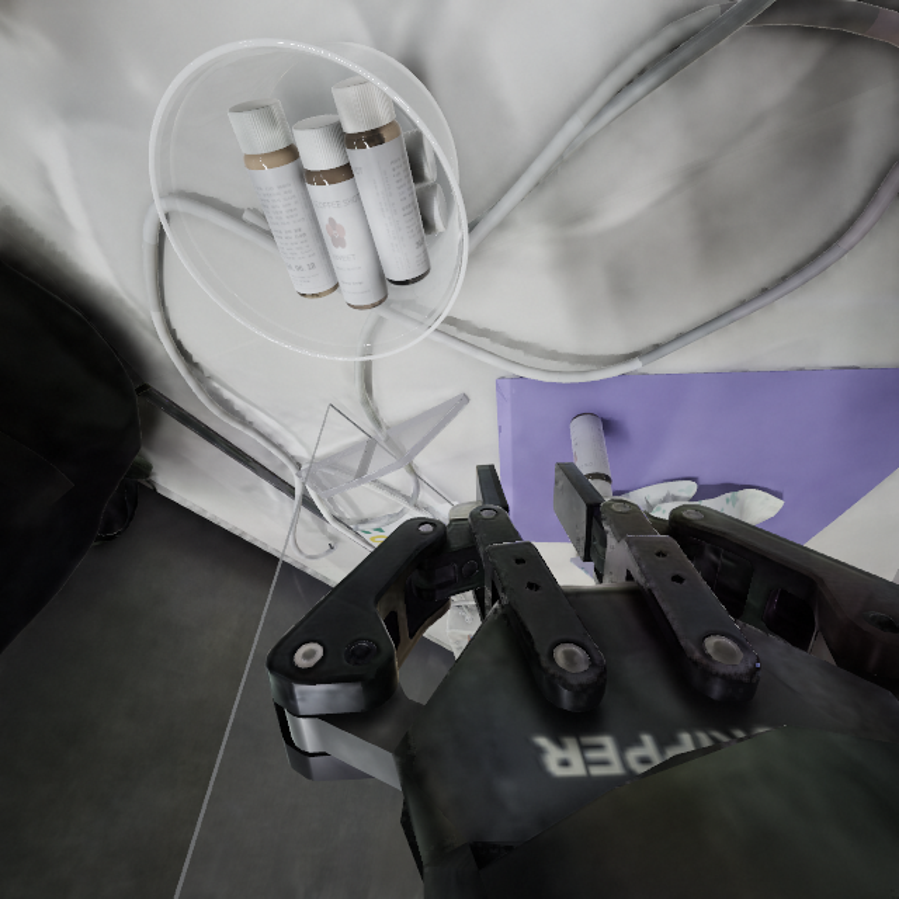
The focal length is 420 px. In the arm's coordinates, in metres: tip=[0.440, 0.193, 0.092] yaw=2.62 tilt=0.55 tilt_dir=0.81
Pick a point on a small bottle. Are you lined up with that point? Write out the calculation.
Small bottle: pixel (372, 141)
Where the gripper would land: (520, 293)
Offset right in the picture ≈ -0.067 m
Offset up in the picture ≈ 0.090 m
Picture right, in the arm's axes = (cos(yaw), sin(yaw)) = (cos(2.62), sin(2.62)) = (-0.867, 0.498)
Picture up, in the arm's axes = (-sin(yaw), cos(yaw)) = (-0.498, -0.867)
Move = offset right × picture right + offset up × picture up = -0.067 × (-0.867, 0.498) + 0.090 × (-0.498, -0.867) = (0.013, -0.111) m
New position = tip + move = (0.440, 0.193) + (0.013, -0.111) = (0.453, 0.082) m
Distance to move = √(0.013² + (-0.111)²) = 0.112 m
Lined up (within 0.02 m)? 0.112 ≥ 0.02, so no
